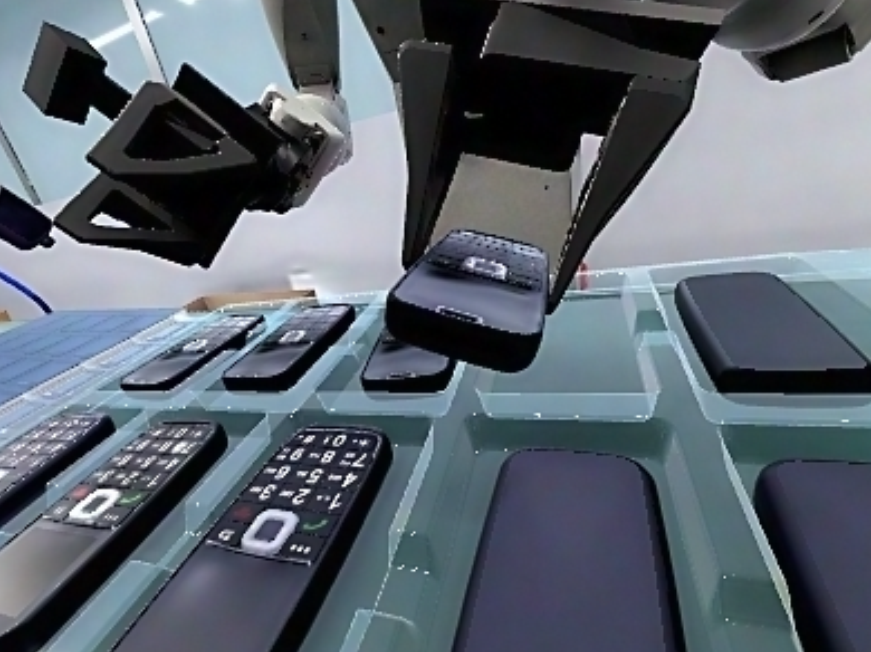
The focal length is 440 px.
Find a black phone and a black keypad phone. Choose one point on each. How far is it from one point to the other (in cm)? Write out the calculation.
Black phone: pixel (463, 286), depth ~ 16.2 cm
Black keypad phone: pixel (157, 474), depth ~ 20.5 cm
Offset across the image ~ 15.8 cm
Depth offset = 20.5 - 16.2 = 4.3 cm
Straight-line distance = sqrt(offset across the image**2 + depth offset**2) = sqrt(15.8**2 + 4.3**2) = 16.4 cm
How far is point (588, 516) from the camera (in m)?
0.135
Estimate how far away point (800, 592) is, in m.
0.107
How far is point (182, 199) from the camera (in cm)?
28.1
